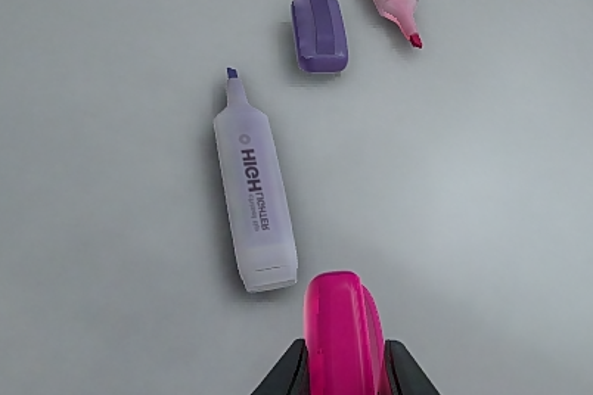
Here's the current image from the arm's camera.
The side offset from the fingertips to the purple cap at (322, 49) works out to 1.2 centimeters left.
Looking down the gripper's axis, the fingertips are behind the purple cap at (322, 49) by 14.9 centimeters.
Taken left-right from the claw, the purple highlighter at (255, 180) is located 3.8 centimeters left.
The forward offset of the purple highlighter at (255, 180) from the gripper's fingertips along the gripper's pointing direction is 9.1 centimeters.
In end-effector coordinates, the vertical delta from the gripper's pointing axis to the purple highlighter at (255, 180) is 1.4 centimeters up.
